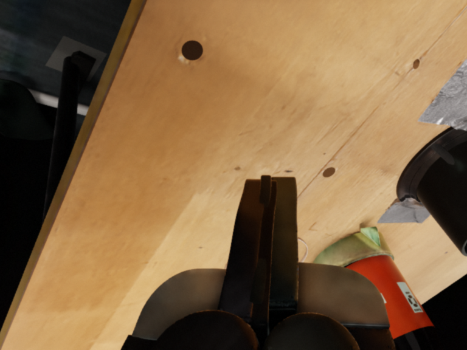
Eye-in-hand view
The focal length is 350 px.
- How much does the wrist need to advance for the fingertips to be even with the black jar holder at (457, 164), in inches? Format: JSON
- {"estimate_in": 6.2}
- Could you work out how far sideways the hand has to go to line up with the spot at (309, 25), in inches? Format: JSON Count left as positive.
- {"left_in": -0.6}
- Nearest to the fingers out of the spot at (410, 61) and the spot at (190, 37)? Format: JSON
- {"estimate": "spot at (190, 37)"}
